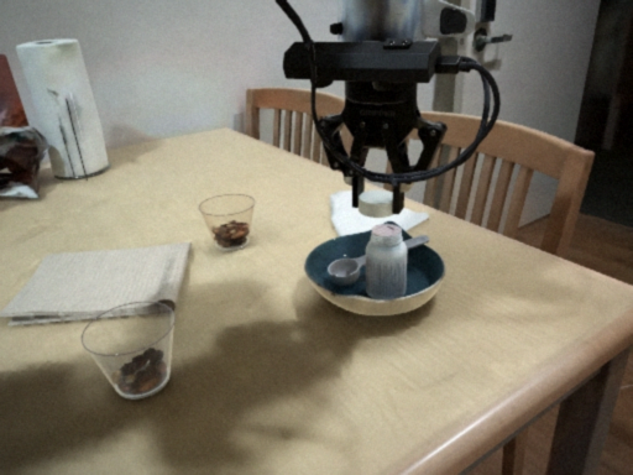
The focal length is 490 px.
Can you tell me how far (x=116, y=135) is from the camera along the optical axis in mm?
1476

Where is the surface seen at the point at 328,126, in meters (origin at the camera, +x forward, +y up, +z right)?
(0.538, 0.121, 0.013)

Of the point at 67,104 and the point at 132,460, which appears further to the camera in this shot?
the point at 67,104

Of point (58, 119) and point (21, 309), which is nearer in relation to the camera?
point (21, 309)

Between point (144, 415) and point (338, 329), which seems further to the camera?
point (338, 329)

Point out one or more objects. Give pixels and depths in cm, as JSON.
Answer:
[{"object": "wooden dining chair", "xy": [571, 170], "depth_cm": 82.2}, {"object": "clear cup", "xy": [141, 325], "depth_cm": 52.6}, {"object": "white bottle cap", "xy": [369, 201], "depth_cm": 55.0}, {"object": "white paper towel roll", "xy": [47, 61], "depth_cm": 102.0}]

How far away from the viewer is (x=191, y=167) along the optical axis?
118.3cm

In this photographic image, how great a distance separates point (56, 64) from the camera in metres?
1.029

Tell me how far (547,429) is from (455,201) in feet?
3.405

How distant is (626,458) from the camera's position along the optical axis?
4.231ft

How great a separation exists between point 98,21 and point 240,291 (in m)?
1.078

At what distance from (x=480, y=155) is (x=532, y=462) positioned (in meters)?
1.285

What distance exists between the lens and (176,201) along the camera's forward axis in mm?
983

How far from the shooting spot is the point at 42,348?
0.569 meters

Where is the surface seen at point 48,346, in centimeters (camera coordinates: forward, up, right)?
(57.1, -12.7, -31.0)

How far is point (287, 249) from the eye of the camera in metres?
0.767

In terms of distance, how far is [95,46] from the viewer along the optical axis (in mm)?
1367

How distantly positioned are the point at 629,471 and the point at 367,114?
1.275m
